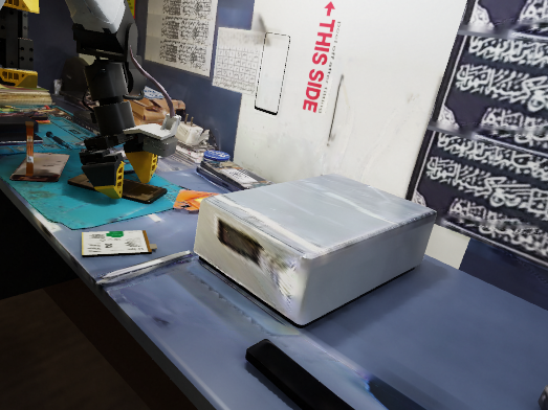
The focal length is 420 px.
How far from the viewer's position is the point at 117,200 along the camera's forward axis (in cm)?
65.0

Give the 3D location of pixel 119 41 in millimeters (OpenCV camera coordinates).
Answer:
(-221, -236, 586)

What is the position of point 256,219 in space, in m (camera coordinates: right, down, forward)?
(-0.020, 0.016, 0.465)

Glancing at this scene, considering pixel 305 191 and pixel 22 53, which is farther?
pixel 22 53

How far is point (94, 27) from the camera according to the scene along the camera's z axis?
56.3 centimetres

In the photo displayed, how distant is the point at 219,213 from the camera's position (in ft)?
1.553

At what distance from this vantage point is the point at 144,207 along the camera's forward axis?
2.105 ft

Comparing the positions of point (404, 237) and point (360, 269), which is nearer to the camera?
point (360, 269)

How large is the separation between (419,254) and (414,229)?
0.185 feet

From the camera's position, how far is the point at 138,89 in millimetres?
707

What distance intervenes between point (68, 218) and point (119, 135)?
145mm

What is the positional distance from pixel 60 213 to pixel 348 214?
0.398 metres

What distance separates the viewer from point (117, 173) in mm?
614

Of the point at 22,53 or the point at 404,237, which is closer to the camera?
the point at 404,237

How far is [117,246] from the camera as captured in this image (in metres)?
0.517

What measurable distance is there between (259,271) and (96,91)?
0.388 m

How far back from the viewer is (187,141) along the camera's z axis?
92.5 centimetres
